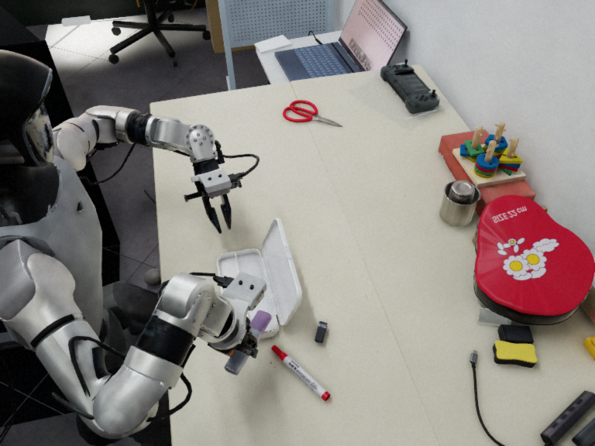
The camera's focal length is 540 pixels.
**Question:** Tell me if pixel (337, 384) is nearer to the camera than 700 mm.
a: Yes
b: No
**Answer:** b

**Question:** Tell me if pixel (227, 99) is nearer to the camera than 3200 mm.
a: Yes
b: No
**Answer:** a

**Question:** Tell me if the white rectangular slab located at (273, 42) is nearer to the camera than 5000 mm.
a: No
b: Yes
**Answer:** b

**Question:** Tell me if the clear plastic bag located at (393, 106) is nearer to the camera than 3300 mm.
a: Yes
b: No
**Answer:** a

